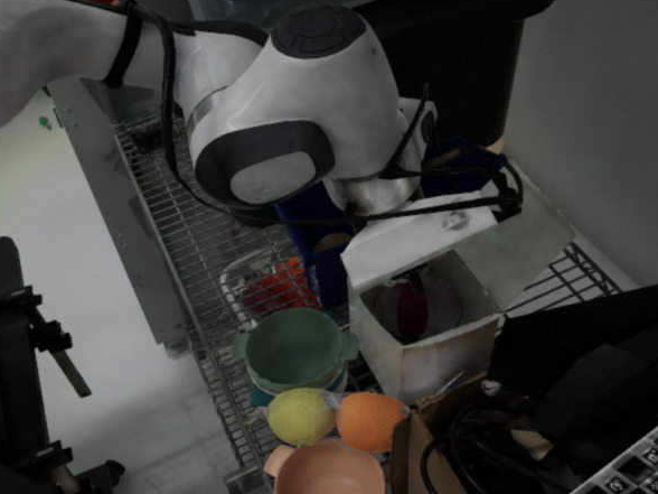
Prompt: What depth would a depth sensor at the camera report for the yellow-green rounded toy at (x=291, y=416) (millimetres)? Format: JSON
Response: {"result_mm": 825}

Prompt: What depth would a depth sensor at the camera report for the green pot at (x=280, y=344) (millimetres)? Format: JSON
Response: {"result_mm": 974}

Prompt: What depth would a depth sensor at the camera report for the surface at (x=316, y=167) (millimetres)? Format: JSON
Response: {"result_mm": 600}

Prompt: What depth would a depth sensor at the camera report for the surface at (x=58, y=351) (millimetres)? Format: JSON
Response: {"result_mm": 1099}

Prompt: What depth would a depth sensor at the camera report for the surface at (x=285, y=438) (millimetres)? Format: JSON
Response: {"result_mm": 843}

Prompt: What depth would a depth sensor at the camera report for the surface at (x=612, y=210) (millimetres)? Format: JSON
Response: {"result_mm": 1937}

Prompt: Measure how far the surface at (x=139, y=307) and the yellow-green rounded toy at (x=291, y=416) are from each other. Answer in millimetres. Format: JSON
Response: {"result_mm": 1331}

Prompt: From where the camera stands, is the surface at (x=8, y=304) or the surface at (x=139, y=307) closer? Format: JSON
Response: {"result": "surface at (x=8, y=304)"}

